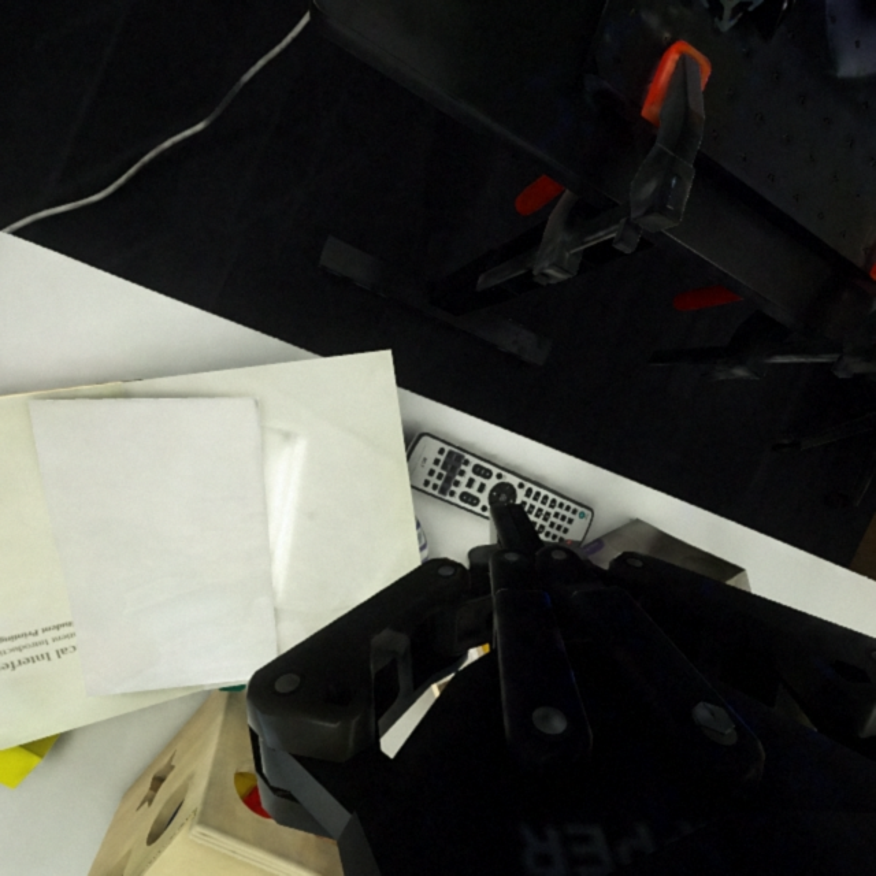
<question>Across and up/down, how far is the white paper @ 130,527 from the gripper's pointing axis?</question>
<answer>Move the gripper 232mm left and 61mm down.</answer>
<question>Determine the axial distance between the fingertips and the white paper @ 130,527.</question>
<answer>135mm in the pointing direction.</answer>
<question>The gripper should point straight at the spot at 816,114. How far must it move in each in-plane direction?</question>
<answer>The move is 221mm right and 204mm up.</answer>
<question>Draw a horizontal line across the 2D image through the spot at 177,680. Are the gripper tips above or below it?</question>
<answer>The gripper tips appear above the spot at 177,680 in the 2D image.</answer>
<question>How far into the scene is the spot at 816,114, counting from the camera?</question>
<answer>It's 282mm away.</answer>
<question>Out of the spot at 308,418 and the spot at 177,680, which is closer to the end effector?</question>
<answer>I'd say the spot at 308,418.</answer>
